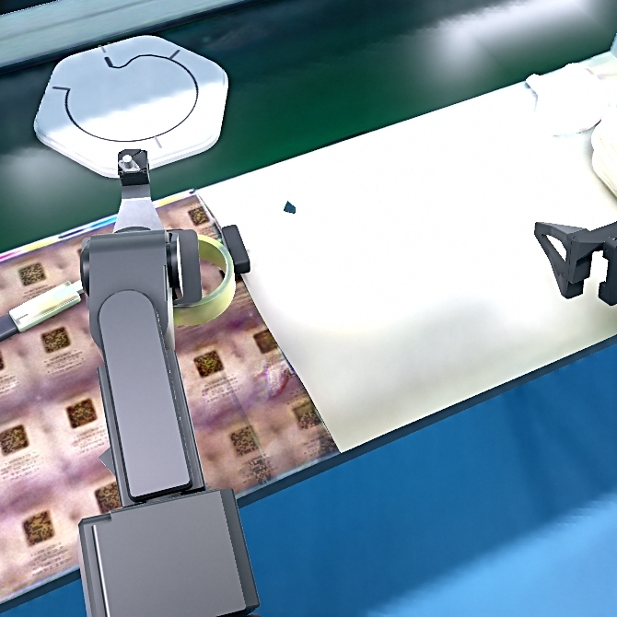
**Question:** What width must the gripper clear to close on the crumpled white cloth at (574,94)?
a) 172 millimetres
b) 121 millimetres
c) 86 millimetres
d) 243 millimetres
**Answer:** c

